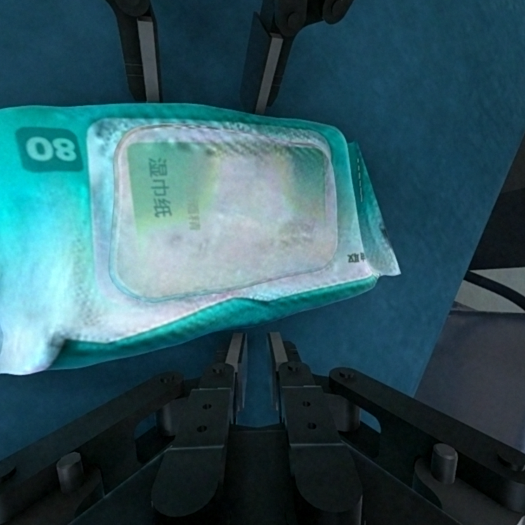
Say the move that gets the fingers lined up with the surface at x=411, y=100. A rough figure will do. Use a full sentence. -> Lining up the fingers on the surface at x=411, y=100 means moving them 0.13 metres right and 0.17 metres up.
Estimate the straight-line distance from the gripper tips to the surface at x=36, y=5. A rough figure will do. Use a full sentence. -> The gap between the jaw tips and the surface at x=36, y=5 is about 0.19 metres.
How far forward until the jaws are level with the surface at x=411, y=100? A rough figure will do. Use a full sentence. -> The along-axis distance from the fingertips to the surface at x=411, y=100 works out to 0.13 metres.
